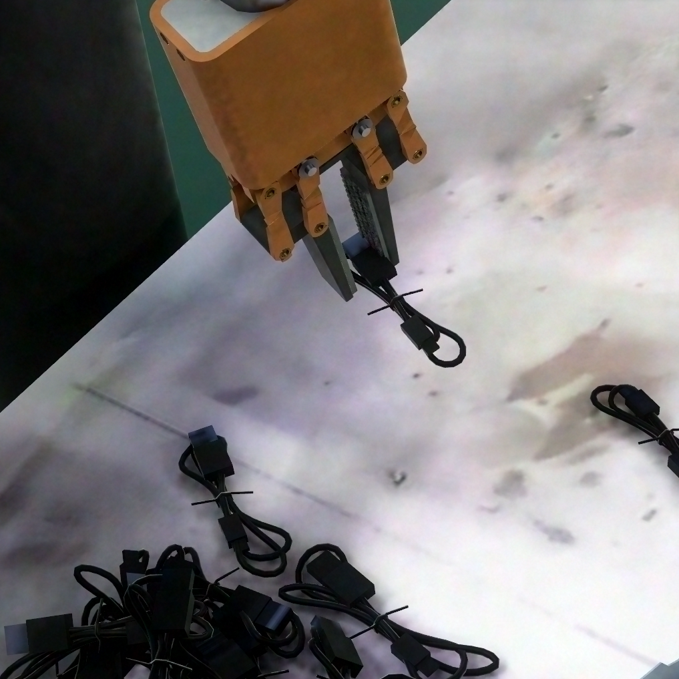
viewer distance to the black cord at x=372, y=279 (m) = 0.70
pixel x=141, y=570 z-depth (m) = 0.62
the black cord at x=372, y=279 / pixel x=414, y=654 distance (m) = 0.19
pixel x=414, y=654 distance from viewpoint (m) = 0.60
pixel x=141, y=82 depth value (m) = 0.84
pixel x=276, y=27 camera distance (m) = 0.54
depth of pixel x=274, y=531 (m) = 0.66
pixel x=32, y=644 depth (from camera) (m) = 0.61
